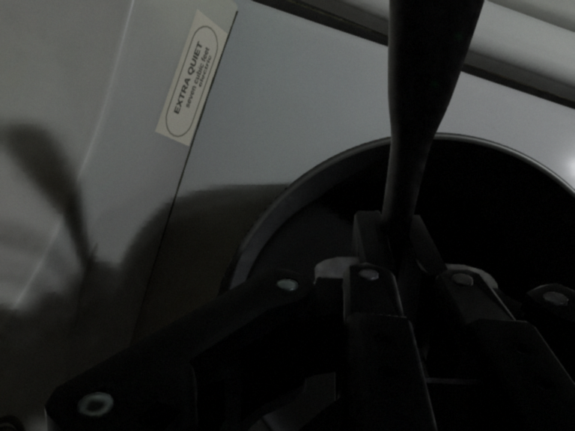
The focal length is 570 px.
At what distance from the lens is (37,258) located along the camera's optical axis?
27.4 cm

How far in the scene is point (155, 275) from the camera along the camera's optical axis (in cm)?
34.7

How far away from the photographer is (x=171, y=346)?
0.318 feet

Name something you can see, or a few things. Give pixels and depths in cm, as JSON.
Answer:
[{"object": "utensil", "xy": [439, 50], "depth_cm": 12.0}]

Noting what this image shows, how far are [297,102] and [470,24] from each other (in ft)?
0.774

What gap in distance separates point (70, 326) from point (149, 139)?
109 mm

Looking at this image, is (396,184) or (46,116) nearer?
(396,184)

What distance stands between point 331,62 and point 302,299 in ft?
0.856

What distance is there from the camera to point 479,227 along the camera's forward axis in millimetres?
338

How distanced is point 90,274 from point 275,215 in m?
0.115

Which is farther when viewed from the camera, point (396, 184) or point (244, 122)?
point (244, 122)

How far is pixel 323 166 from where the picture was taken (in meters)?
0.232

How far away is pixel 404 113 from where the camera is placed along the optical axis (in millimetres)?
128

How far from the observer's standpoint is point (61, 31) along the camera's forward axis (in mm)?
281

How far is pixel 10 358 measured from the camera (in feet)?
0.894

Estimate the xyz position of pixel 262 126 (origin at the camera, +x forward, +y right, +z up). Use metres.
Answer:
(0.348, -0.015, 0.054)

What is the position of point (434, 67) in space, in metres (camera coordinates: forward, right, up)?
(0.122, 0.032, 0.032)

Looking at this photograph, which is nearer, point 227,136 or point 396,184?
point 396,184
